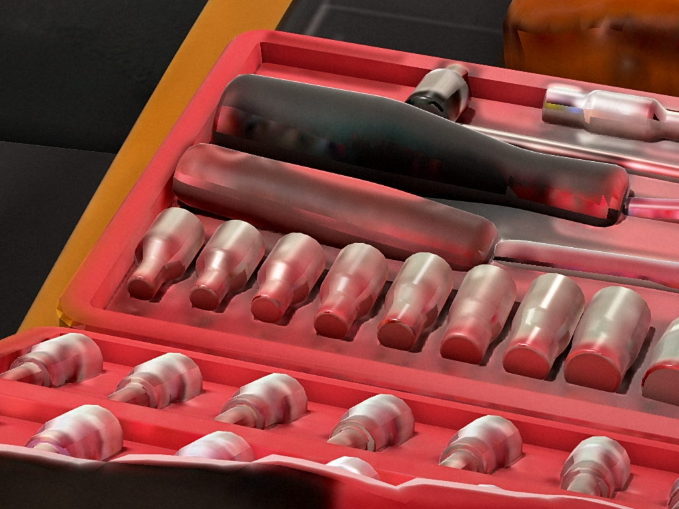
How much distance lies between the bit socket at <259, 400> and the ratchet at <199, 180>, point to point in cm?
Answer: 10.1 cm
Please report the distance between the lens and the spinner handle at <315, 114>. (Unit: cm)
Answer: 60.6 cm
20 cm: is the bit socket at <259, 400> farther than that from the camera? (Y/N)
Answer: Y
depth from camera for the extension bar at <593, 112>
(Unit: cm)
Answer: 62.4 cm
